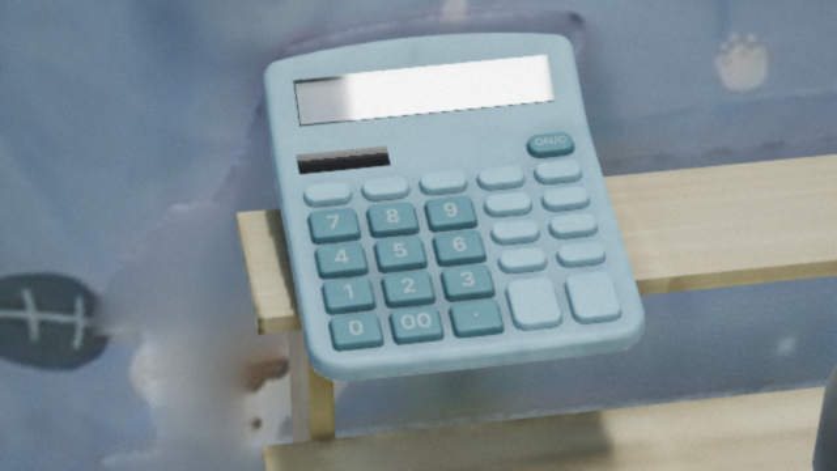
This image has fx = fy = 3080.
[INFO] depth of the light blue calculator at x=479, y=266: 1115 mm
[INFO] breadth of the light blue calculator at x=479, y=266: 122 mm
